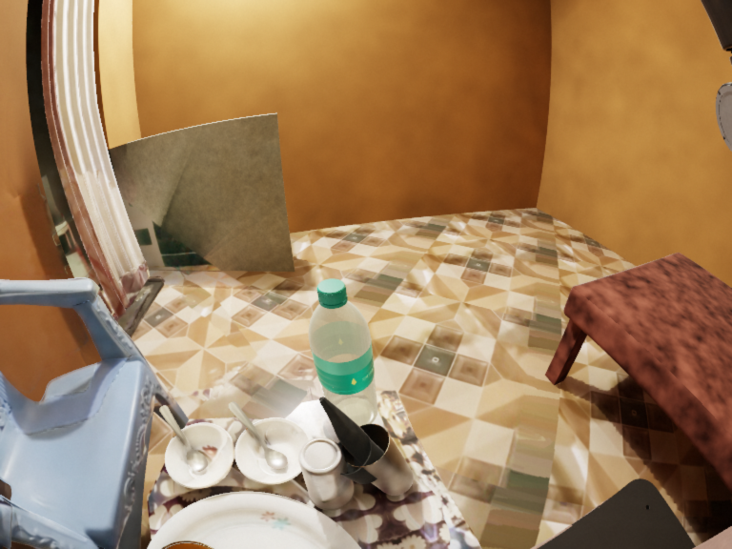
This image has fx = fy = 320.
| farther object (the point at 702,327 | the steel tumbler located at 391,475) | the point at 702,327 |
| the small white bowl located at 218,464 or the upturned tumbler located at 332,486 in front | the upturned tumbler |
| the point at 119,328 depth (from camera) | 22.2 inches |
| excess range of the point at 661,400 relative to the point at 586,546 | 6.6 inches |
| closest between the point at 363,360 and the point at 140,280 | the point at 363,360 |
